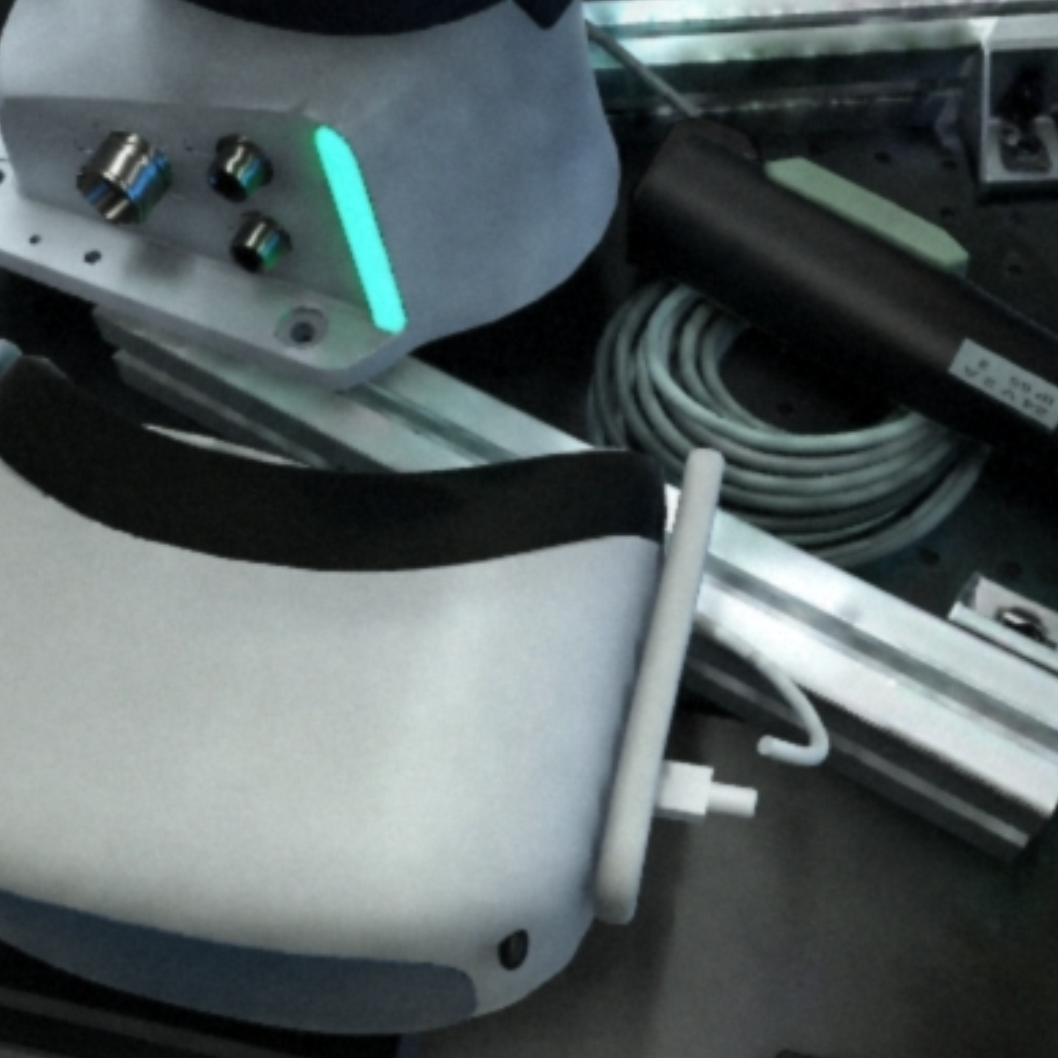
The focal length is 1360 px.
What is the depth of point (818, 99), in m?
0.52
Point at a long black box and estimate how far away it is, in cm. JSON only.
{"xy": [829, 288], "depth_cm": 43.1}
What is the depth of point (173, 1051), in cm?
37.0
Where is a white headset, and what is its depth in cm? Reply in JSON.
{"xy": [373, 843], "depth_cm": 25.2}
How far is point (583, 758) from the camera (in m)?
0.27
